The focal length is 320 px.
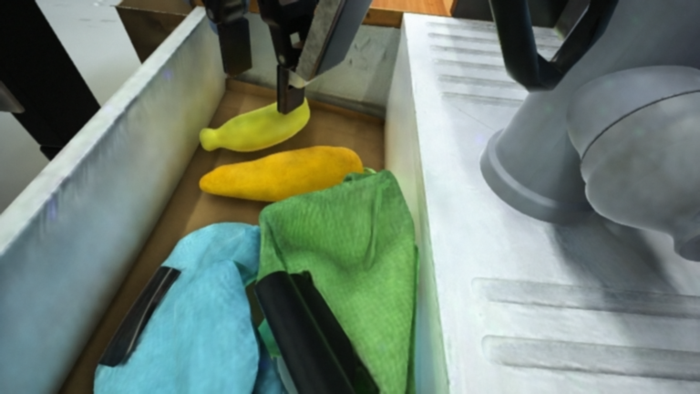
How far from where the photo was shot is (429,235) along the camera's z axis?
0.377 ft

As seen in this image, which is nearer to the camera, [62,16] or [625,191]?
[625,191]

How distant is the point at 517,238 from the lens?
0.116 metres

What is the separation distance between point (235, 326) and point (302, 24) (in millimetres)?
169

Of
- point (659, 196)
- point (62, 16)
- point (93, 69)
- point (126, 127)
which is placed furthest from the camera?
point (62, 16)

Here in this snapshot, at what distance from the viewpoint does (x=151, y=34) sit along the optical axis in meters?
0.678

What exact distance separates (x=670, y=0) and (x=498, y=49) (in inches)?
5.95

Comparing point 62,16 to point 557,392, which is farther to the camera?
point 62,16

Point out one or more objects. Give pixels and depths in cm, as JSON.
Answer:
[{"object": "green cloth", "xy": [358, 319], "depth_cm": 10.6}, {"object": "yellow banana toy", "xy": [273, 126], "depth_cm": 23.5}]

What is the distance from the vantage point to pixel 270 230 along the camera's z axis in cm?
12.7

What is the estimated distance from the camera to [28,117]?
1.206ft

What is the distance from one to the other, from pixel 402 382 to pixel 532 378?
0.117 feet

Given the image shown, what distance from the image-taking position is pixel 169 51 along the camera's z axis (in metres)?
0.201

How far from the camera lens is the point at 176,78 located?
0.206 meters

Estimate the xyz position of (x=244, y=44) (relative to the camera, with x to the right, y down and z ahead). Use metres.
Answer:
(-0.075, -0.109, 0.226)

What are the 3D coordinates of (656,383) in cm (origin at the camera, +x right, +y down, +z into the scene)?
(8.5, 5.2, 8.8)

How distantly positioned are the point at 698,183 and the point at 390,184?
3.21 inches

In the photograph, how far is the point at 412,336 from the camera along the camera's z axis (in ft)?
0.369
